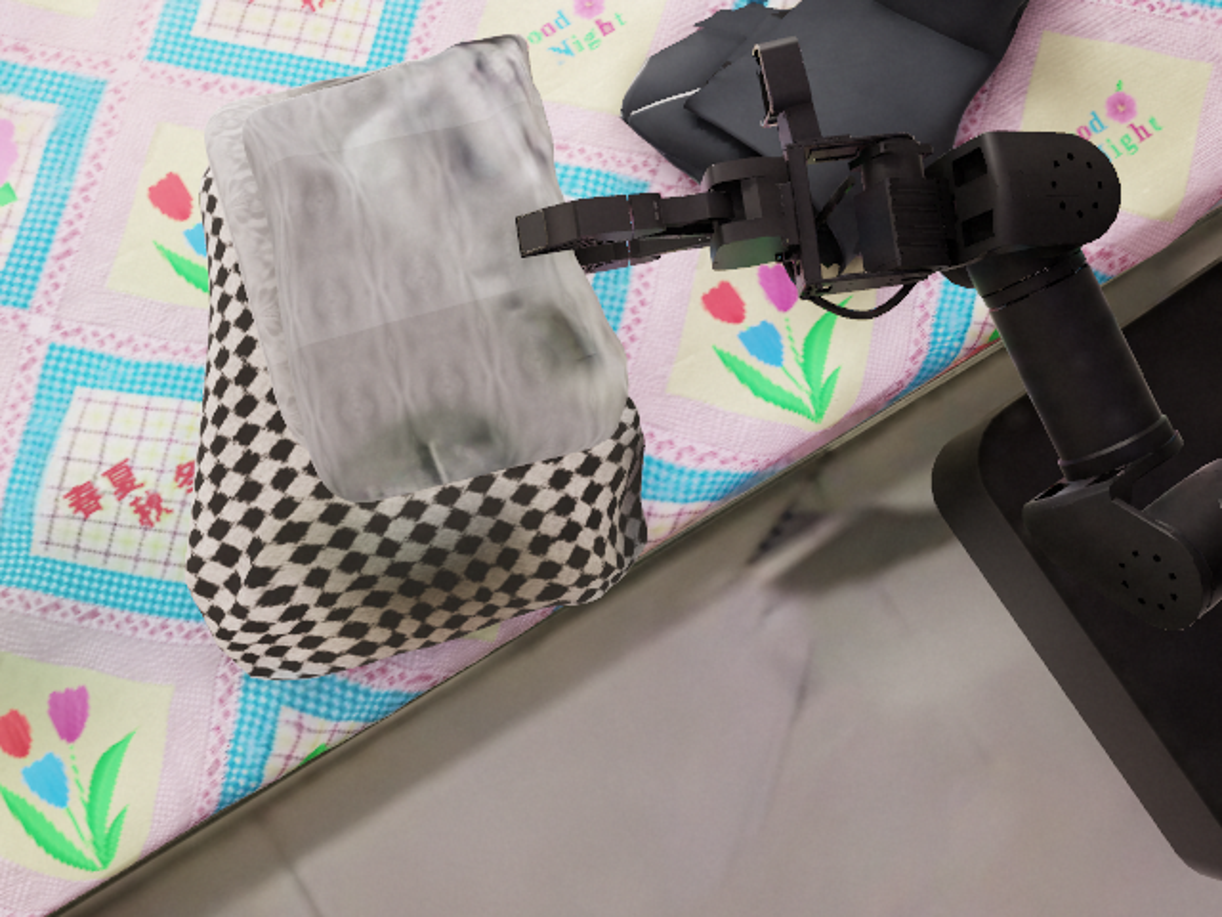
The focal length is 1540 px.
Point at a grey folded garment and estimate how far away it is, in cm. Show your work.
Location: (314, 211)
Endpoints: (364, 72), (478, 475)
Apparent size = √((478 − 364)² + (475 − 72)²) = 419 px
Real size ≈ 27.8 cm
Depth = focal length × real size / apparent size = 1540 × 27.8 / 419 = 102.2 cm
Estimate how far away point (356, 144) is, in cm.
100.1
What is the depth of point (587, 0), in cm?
135.9
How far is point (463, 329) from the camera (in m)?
1.014
